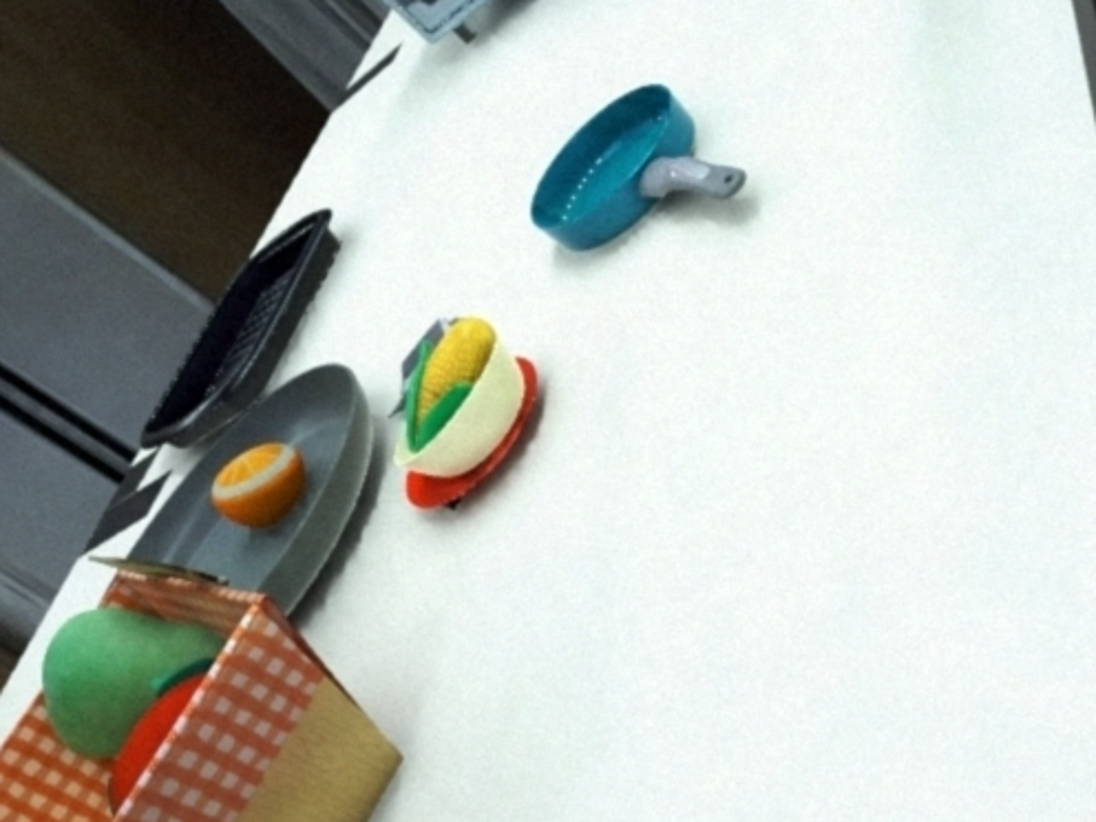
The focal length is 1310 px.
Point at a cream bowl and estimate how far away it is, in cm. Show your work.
Location: (460, 456)
Edges: (417, 470), (519, 369)
Size in pixels = sqrt((519 - 417)^2 + (470 - 369)^2) = 144 px
Real size ≈ 7.0 cm
Depth = focal length * real size / size in pixels = 1310 * 7.0 / 144 = 63.7 cm
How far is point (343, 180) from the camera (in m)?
1.309
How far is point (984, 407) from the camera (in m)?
0.444
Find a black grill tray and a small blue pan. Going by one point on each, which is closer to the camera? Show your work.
Black grill tray: pixel (219, 361), depth ≈ 115.1 cm
Small blue pan: pixel (652, 127), depth ≈ 81.1 cm
Compare the depths: 81.1 < 115.1
Closer: small blue pan
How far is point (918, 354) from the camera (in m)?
0.488
